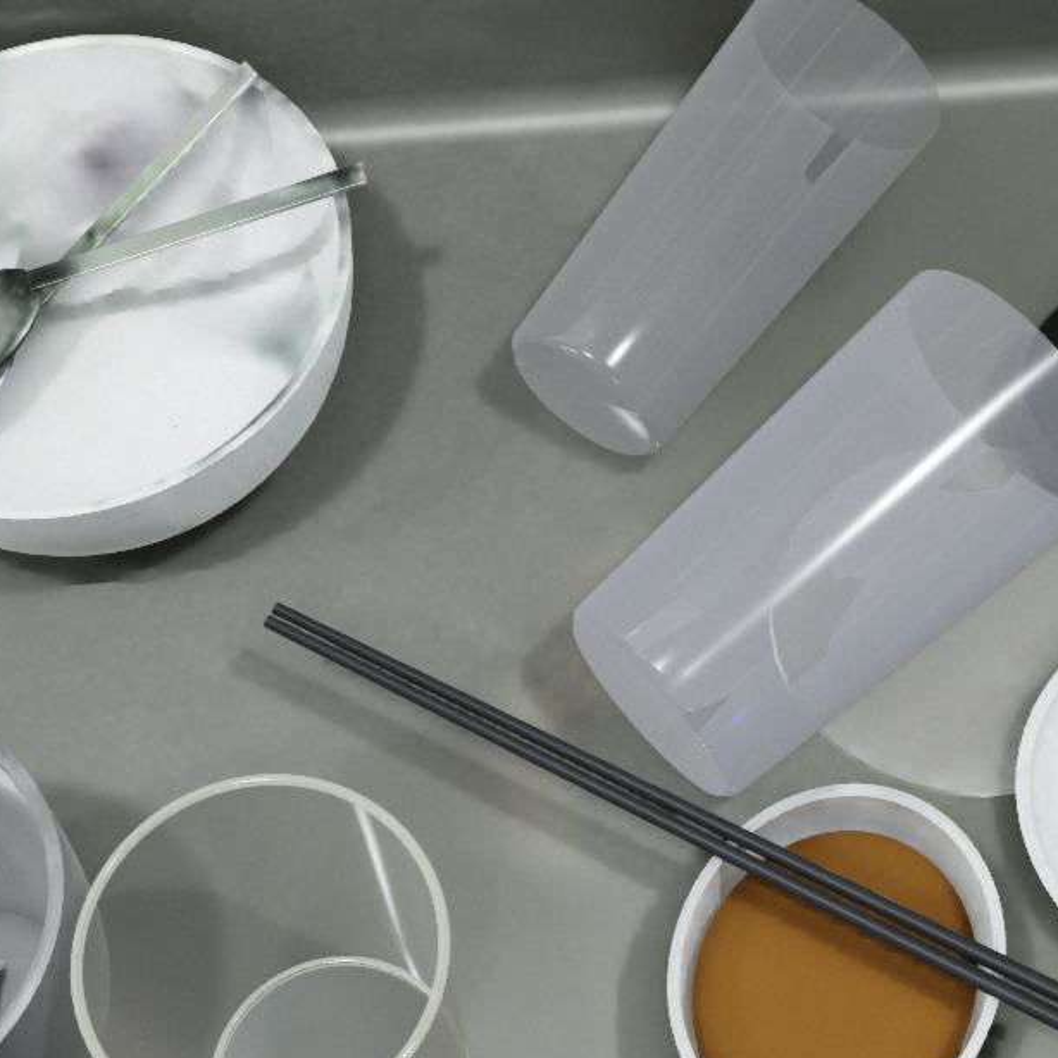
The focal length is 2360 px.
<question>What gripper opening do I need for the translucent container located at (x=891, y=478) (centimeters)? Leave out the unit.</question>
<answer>7.3</answer>
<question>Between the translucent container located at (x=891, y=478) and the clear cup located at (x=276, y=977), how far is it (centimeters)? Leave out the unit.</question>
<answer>21.1</answer>
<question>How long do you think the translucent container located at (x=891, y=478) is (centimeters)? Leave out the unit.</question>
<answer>14.9</answer>
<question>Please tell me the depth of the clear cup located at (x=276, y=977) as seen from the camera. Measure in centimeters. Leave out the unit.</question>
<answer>63.8</answer>
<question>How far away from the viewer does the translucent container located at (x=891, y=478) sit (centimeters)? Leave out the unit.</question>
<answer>60.7</answer>
